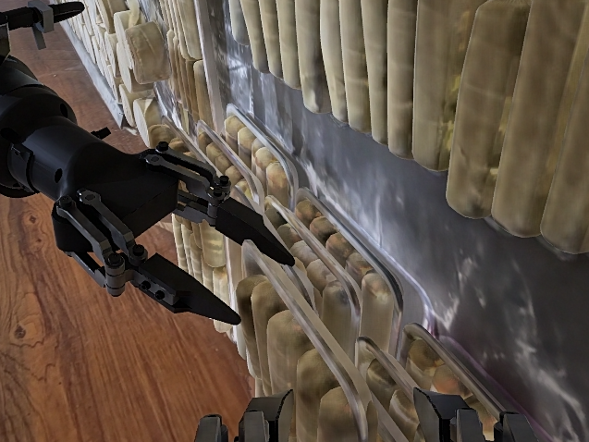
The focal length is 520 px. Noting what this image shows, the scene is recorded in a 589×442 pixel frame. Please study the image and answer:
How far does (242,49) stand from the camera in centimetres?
47.4

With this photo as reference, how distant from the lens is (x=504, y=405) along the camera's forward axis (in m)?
0.290

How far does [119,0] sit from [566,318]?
0.825 meters

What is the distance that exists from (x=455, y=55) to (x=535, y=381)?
16.7 centimetres

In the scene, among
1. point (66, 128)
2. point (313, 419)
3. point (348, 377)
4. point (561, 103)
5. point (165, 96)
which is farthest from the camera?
point (165, 96)

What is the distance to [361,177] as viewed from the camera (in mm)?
354

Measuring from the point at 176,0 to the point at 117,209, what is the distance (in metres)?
0.295

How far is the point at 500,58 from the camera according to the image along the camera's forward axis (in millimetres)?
192

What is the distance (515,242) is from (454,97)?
2.96 inches

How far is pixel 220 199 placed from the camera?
1.076 ft

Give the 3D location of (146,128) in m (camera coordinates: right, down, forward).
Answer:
(-0.251, -0.158, 0.887)

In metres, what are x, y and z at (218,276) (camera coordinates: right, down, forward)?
(-0.068, 0.051, 0.468)

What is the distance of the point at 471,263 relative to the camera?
0.277 meters

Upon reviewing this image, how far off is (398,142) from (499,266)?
0.265 feet

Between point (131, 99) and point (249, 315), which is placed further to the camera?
point (131, 99)

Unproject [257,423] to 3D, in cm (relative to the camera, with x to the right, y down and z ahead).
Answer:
(-1.1, 5.8, 14.7)

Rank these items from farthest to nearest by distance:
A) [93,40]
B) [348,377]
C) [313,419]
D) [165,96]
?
1. [93,40]
2. [165,96]
3. [313,419]
4. [348,377]

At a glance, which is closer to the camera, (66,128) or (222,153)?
(66,128)

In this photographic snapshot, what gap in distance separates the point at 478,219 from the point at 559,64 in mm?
104

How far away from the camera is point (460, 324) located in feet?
0.993

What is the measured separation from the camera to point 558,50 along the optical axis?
0.554 feet

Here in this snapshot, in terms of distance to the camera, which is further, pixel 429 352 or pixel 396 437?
pixel 429 352

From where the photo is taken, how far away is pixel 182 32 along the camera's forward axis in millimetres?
531
